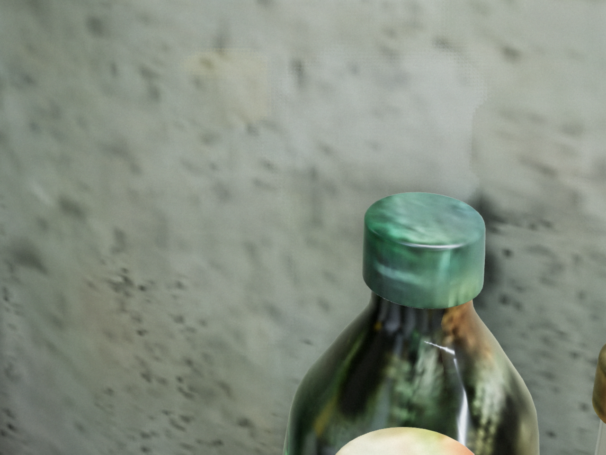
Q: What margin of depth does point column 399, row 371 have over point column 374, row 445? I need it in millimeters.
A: 109
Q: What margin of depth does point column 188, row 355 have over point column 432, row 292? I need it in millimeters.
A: 123
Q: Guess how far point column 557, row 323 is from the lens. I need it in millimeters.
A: 366
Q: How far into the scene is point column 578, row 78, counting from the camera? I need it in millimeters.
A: 332
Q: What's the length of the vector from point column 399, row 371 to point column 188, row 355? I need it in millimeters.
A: 129
